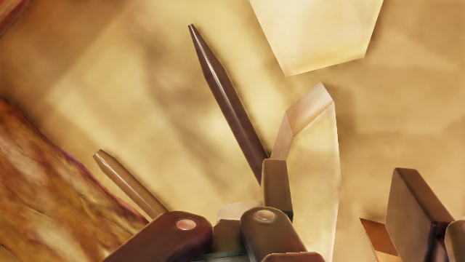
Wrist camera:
Q1. In the wrist view, how should the gripper be shifted to sit in line with the dark pen at <249, 145>?
A1. left: 0.028m, then up: 0.001m

Q2. Under 0.11m from my fingertips to the brown pen at <122, 181>?
A2. yes

Q3. Give the lateral move that would center the gripper on the point at <458, 135>.
A3. right: 0.057m

